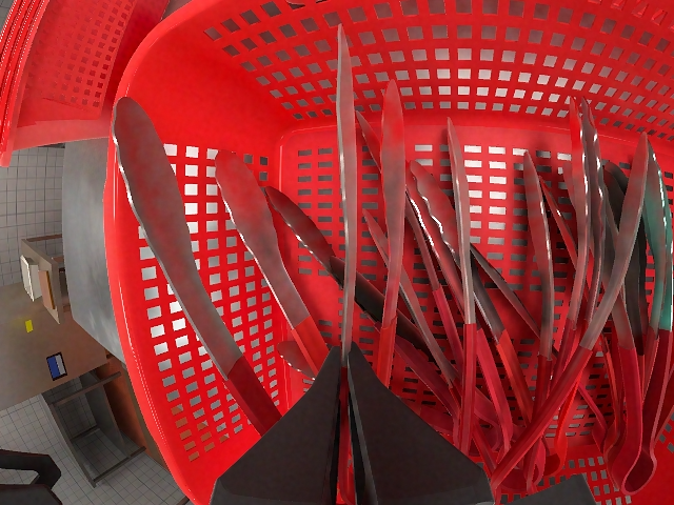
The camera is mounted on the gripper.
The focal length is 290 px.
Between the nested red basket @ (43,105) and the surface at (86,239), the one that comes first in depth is the nested red basket @ (43,105).
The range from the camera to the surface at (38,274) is 42 inches.
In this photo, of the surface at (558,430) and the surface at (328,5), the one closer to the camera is the surface at (328,5).
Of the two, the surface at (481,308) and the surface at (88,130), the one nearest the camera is the surface at (481,308).
